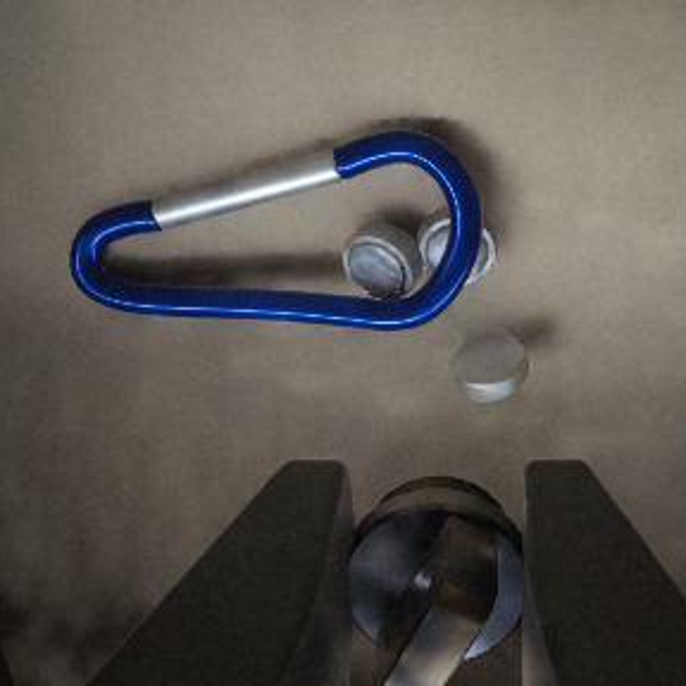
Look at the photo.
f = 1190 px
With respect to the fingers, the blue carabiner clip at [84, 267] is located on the left.
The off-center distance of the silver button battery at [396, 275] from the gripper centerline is 0.2 inches left.
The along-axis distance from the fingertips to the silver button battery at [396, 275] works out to 1.9 inches.
